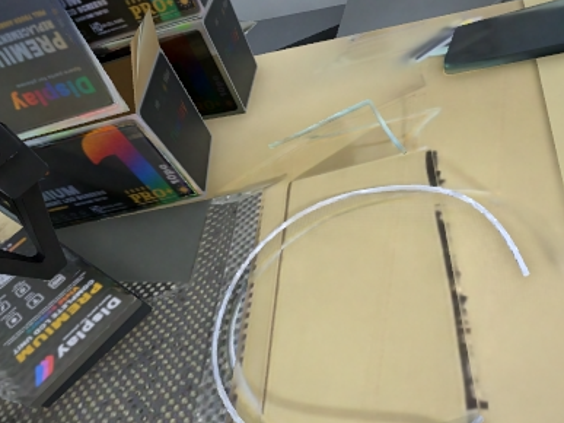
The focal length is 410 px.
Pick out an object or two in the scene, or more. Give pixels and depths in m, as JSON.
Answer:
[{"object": "dark grey packet", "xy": [13, 346], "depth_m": 0.323}, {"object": "black phone", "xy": [507, 37], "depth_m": 0.404}]

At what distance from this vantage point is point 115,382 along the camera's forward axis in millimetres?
300

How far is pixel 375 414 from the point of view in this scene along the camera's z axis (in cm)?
22.0

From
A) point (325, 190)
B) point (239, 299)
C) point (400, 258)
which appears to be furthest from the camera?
point (325, 190)

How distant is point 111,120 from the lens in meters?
0.349

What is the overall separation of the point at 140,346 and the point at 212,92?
28.2cm

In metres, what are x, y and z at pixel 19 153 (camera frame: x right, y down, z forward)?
(-0.104, -0.022, 0.185)

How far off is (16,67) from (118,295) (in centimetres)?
17.7

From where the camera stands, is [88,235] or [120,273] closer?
[120,273]

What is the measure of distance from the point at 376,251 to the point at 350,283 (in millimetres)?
33

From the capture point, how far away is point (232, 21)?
1.630ft

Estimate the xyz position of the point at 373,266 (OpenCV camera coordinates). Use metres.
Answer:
(0.068, 0.041, 0.289)

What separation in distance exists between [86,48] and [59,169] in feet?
0.392

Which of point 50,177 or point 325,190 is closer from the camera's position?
point 325,190

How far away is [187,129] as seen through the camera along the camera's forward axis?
418mm

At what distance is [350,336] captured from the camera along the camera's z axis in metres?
0.258

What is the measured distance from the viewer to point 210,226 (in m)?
0.378

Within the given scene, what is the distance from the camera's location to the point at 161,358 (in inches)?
11.84
